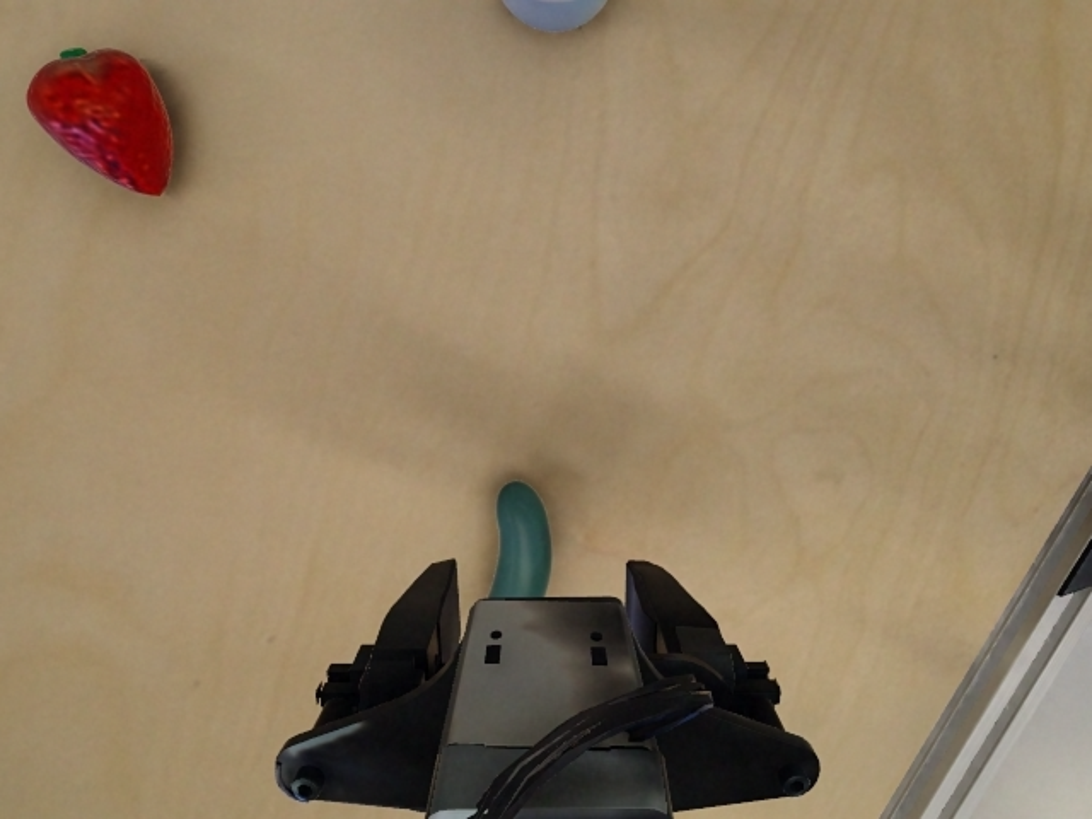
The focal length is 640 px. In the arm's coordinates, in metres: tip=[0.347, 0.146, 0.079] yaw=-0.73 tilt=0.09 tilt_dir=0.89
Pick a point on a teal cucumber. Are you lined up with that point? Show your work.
Teal cucumber: at (524, 546)
Where the gripper would land: (547, 505)
Error right in the image ≈ -0.008 m
Error up in the image ≈ -0.009 m
Image right, in the arm's axes = (cos(yaw), sin(yaw)) = (cos(-0.73), sin(-0.73)) = (0.745, -0.667)
Image up, in the arm's axes = (-sin(yaw), cos(yaw)) = (0.667, 0.745)
Move = error right * image right + error up * image up = -0.008 * (0.745, -0.667) + (-0.009) * (0.667, 0.745) = (-0.012, -0.001) m
New position = tip + move = (0.347, 0.146) + (-0.012, -0.001) = (0.335, 0.145) m
Distance to move = sqrt((-0.012)^2 + (-0.001)^2) = 0.012 m
Lined up (within 0.02 m)? 0.012 < 0.02, so yes
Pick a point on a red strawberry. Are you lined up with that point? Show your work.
Red strawberry: at (133, 139)
Where the gripper would land: (547, 505)
Error right in the image ≈ -0.140 m
Error up in the image ≈ 0.139 m
Image right, in the arm's axes = (cos(yaw), sin(yaw)) = (cos(-0.73), sin(-0.73)) = (0.745, -0.667)
Image up, in the arm's axes = (-sin(yaw), cos(yaw)) = (0.667, 0.745)
Move = error right * image right + error up * image up = -0.140 * (0.745, -0.667) + 0.139 * (0.667, 0.745) = (-0.012, 0.197) m
New position = tip + move = (0.347, 0.146) + (-0.012, 0.197) = (0.335, 0.343) m
Distance to move = sqrt((-0.012)^2 + 0.197^2) = 0.197 m
Lined up (within 0.02 m)? 0.197 >= 0.02, so no
